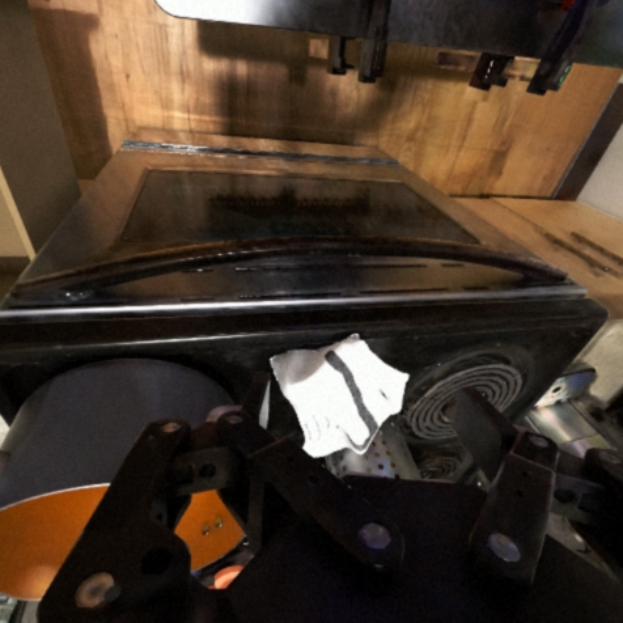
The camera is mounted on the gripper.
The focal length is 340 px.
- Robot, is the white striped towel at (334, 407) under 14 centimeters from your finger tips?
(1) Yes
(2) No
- (2)
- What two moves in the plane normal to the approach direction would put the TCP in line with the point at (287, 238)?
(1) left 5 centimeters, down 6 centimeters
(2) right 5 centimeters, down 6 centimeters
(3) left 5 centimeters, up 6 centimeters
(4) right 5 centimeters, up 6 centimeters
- (3)
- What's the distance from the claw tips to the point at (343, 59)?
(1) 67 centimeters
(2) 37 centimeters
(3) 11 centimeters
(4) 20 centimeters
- (2)
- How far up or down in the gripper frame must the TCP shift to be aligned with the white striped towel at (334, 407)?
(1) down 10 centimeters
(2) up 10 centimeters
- (1)
